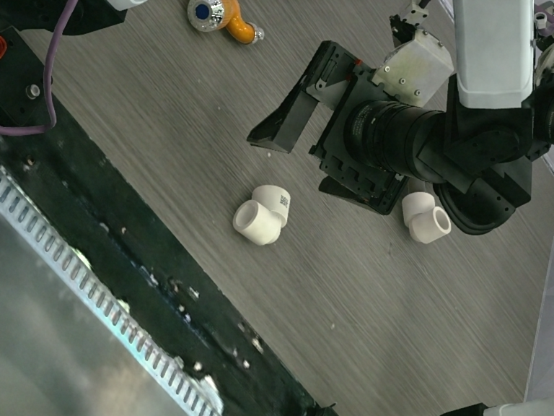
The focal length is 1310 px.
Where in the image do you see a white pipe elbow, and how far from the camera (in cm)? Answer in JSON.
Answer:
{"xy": [251, 214], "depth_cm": 127.0}

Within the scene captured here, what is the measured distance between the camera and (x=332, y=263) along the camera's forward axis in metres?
1.383

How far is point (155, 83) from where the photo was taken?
1.229 metres

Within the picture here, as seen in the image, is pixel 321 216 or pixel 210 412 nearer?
pixel 210 412

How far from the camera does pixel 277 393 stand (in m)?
1.237

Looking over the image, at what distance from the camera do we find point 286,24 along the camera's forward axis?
4.739ft

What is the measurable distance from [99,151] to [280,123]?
0.519ft

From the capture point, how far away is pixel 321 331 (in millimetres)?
1332

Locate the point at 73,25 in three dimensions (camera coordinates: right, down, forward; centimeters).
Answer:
(-14.8, -13.2, 95.1)

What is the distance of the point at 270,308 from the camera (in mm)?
1274

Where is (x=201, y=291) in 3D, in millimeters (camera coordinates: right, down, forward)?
(-68, 75, 1189)

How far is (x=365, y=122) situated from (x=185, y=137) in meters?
0.219

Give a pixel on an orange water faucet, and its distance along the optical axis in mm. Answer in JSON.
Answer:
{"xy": [198, 18], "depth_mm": 1284}

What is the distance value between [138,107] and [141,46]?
0.066 metres

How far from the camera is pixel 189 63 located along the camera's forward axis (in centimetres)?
128.0

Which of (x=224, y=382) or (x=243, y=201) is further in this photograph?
(x=243, y=201)

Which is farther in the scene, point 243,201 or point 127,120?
point 243,201

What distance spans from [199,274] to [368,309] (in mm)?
283

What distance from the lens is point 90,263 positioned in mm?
1084
